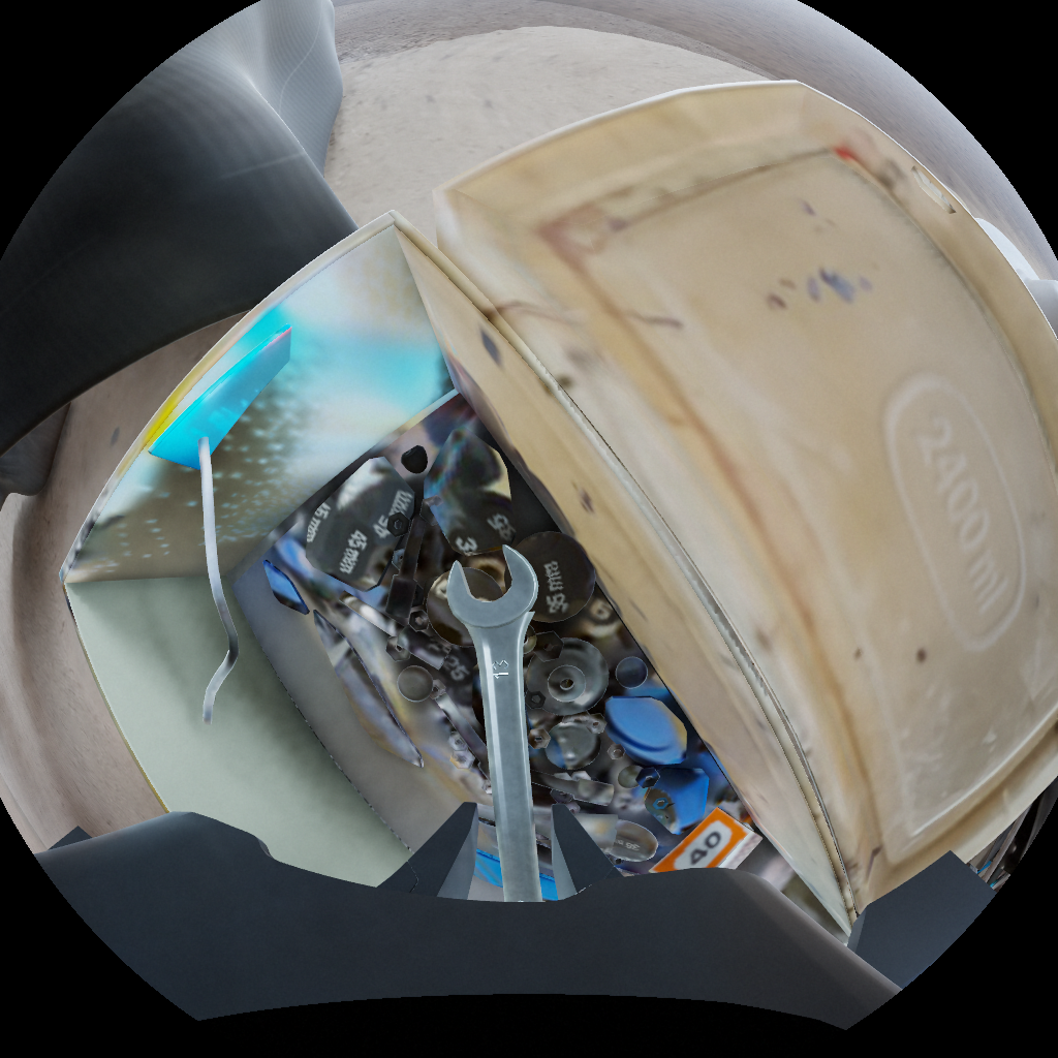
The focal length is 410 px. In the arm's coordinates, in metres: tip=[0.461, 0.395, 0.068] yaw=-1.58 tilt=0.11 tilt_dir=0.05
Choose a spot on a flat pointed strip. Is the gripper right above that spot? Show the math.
Flat pointed strip: pixel (335, 643)
Going straight down, the gripper lands at: (515, 733)
Offset right in the image ≈ -0.082 m
Offset up in the image ≈ 0.038 m
Image right, in the arm's axes = (cos(yaw), sin(yaw)) = (cos(-1.58), sin(-1.58)) = (-0.009, -1.000)
Image up, in the arm's axes = (-sin(yaw), cos(yaw)) = (1.000, -0.009)
Move = offset right × image right + offset up × image up = -0.082 × (-0.009, -1.000) + 0.038 × (1.000, -0.009) = (0.039, 0.082) m
New position = tip + move = (0.461, 0.395) + (0.039, 0.082) = (0.500, 0.477) m
Distance to move = √(0.039² + 0.082²) = 0.091 m
Lined up (within 0.02 m)? 0.091 ≥ 0.02, so no
